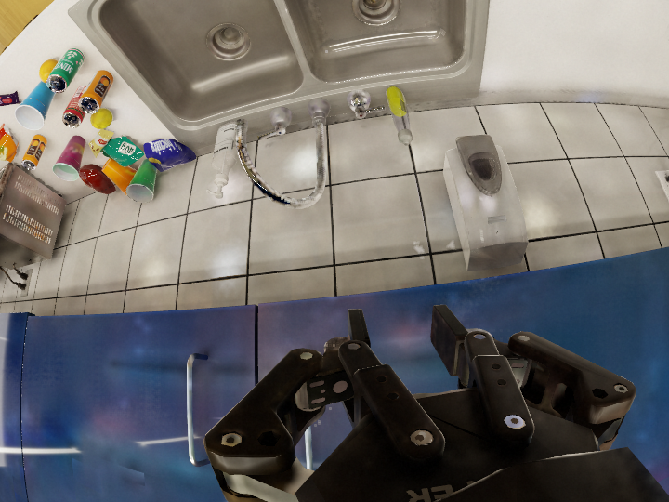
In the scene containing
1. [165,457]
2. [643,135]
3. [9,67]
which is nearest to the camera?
[165,457]

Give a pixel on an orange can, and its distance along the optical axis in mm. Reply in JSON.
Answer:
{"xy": [88, 99], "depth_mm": 540}

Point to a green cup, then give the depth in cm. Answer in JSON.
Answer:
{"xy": [146, 183], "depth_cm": 85.5}

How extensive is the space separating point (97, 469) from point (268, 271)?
1.736 ft

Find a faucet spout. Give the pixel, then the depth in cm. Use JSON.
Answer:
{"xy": [246, 164], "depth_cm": 54.4}

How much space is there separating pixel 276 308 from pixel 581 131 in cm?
89.7

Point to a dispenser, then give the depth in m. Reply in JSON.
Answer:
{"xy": [472, 147], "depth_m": 0.609}

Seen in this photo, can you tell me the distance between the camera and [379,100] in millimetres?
774

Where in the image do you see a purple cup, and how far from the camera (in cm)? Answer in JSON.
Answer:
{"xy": [70, 159], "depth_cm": 70.4}

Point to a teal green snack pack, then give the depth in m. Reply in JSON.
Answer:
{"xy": [122, 154], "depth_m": 0.799}

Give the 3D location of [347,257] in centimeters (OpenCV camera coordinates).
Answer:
(2.6, 1.5, 69.8)

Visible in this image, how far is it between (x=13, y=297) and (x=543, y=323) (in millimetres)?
1761

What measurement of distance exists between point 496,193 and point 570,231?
0.225 metres

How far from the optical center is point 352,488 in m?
0.061

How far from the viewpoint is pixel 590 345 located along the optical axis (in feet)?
0.714

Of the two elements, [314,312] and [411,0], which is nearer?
[314,312]

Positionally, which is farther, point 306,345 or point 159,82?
point 159,82

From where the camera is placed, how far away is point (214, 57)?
29.17 inches

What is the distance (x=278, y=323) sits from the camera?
0.943ft

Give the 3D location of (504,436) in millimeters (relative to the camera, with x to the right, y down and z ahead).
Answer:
(42, 45, 65)

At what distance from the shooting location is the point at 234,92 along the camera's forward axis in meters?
0.795

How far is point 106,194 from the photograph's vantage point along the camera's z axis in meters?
0.990

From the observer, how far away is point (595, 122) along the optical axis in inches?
26.90
